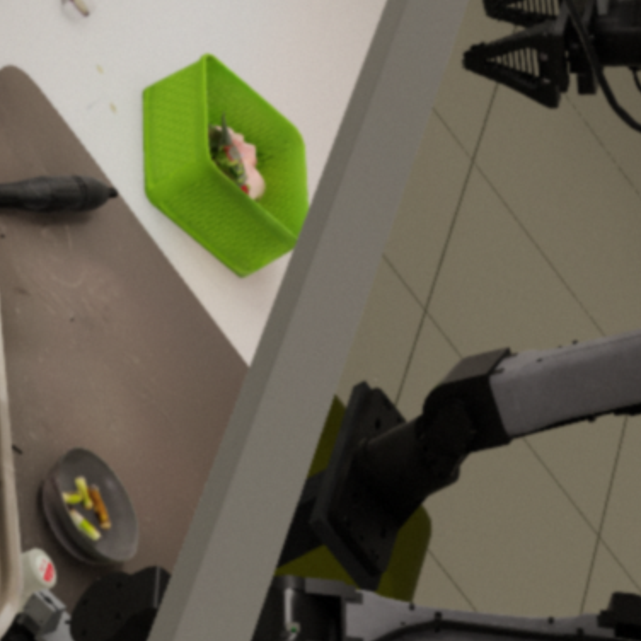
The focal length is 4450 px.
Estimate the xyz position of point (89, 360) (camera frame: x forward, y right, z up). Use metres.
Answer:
(3.409, -0.177, -0.031)

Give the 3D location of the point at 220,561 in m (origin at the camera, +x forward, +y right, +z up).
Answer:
(2.376, -0.053, -0.129)

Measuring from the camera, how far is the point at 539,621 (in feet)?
9.579

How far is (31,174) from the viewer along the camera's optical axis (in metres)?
3.462

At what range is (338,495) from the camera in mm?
3609

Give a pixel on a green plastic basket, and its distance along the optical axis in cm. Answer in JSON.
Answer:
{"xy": [280, 213], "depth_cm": 370.5}

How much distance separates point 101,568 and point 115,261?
32.1cm

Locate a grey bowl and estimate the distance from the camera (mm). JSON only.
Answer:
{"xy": [92, 553], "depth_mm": 3241}

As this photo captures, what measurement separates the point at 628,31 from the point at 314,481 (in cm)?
50.3

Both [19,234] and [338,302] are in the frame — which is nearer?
[338,302]

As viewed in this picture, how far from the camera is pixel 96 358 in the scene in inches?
134.60

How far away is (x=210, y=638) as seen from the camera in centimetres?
233.1

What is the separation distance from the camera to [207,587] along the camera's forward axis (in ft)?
7.715

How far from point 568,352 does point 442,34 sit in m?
0.690

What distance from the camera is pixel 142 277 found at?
3538mm

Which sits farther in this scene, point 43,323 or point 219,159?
point 219,159

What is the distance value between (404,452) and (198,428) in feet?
0.690

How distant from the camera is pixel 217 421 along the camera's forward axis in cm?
353.4

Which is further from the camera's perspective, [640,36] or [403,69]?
[640,36]
